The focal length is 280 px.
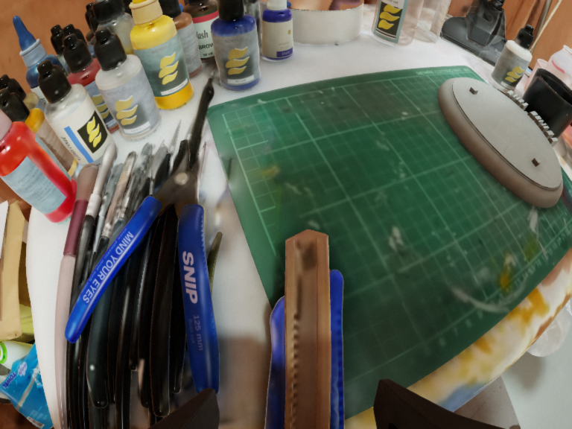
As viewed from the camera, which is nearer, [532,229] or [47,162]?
[47,162]

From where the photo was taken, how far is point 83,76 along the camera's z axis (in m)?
0.144

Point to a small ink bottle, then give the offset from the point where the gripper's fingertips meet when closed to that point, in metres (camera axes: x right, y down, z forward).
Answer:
[276,18], offset (-0.011, -0.225, 0.123)

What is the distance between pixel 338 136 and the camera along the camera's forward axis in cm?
18.3

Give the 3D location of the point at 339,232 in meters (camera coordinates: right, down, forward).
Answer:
(0.028, 0.009, 0.149)

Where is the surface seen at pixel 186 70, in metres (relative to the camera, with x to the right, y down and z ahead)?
(-0.078, -0.112, 0.191)

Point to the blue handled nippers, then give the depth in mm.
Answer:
[200,300], 121 mm

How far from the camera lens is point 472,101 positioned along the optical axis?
0.192 metres

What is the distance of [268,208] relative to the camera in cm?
15.6

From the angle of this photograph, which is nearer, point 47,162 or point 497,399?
point 47,162

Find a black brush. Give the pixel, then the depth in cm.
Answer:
(159,401), 9.5 cm

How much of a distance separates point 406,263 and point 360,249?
2.7 centimetres

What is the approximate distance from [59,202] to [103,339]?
9.4 cm

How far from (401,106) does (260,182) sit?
0.133m

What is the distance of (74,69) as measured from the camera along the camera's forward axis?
0.140m

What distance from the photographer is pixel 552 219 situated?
15.2 centimetres

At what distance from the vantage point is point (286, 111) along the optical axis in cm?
19.6

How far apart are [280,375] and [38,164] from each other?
0.171 meters

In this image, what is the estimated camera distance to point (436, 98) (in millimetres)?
212

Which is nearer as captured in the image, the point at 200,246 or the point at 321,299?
the point at 321,299

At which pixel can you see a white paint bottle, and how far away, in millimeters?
(80, 128), 146 millimeters
